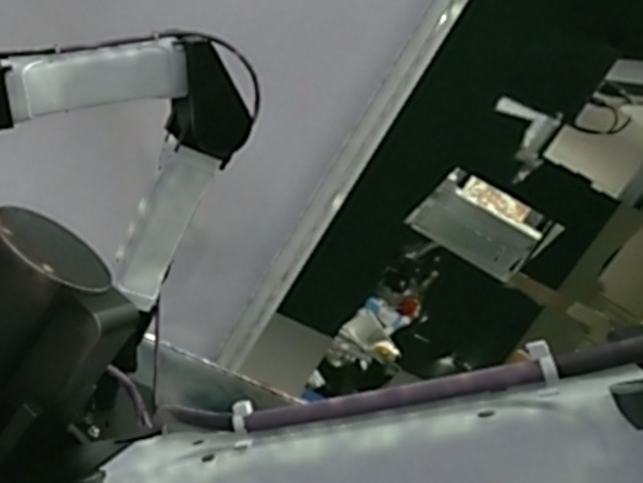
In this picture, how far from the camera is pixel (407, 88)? Approx. 44.6in.
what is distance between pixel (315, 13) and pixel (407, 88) Approx. 7.3in.
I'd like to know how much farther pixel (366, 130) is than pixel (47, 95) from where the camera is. Approx. 20.2in.
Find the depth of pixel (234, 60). Approx. 41.4in.
